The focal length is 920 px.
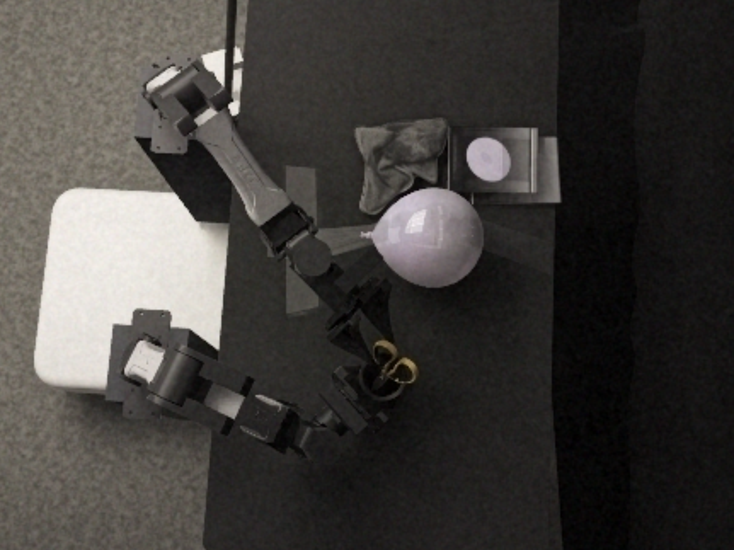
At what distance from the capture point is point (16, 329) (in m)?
2.508

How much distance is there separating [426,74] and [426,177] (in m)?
0.209

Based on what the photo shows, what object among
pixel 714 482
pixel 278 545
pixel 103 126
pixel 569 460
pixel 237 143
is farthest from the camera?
pixel 103 126

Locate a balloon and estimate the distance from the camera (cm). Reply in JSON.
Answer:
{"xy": [419, 251], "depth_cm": 153.2}

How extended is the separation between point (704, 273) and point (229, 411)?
1.044 m

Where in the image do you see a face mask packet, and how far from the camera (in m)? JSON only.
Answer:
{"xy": [487, 171], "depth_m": 1.699}

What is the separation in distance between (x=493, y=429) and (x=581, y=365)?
85.8 cm

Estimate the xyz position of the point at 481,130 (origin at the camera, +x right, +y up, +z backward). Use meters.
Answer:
(0.213, 0.269, -1.719)

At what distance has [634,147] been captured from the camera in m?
2.445

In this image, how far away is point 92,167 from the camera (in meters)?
2.604

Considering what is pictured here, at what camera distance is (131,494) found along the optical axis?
7.900ft

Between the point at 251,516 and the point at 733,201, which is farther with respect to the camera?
the point at 733,201

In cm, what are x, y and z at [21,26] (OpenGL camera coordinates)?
(-101.2, 72.7, -270.0)

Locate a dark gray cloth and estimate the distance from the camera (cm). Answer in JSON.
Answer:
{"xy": [397, 152], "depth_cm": 171.6}

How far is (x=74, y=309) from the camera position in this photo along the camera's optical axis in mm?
2284

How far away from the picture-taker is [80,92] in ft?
8.703

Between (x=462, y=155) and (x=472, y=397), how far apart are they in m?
0.447

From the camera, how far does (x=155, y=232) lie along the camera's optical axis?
232.3 cm

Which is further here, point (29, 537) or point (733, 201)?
point (29, 537)

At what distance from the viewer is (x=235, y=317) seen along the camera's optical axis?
65.51 inches

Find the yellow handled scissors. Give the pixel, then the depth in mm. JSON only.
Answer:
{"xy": [382, 375], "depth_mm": 1551}
